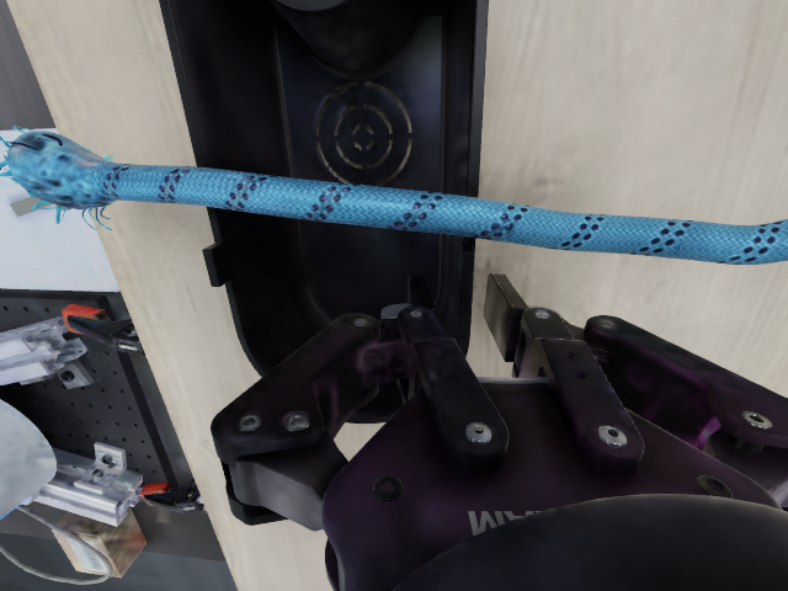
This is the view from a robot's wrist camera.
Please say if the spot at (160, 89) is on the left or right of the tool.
Left.
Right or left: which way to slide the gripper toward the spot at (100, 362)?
Left.
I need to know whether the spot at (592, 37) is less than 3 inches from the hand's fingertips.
No.
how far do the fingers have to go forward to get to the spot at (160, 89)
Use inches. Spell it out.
Two inches.
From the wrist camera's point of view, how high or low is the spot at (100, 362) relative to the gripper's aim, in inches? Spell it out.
Down seven inches.
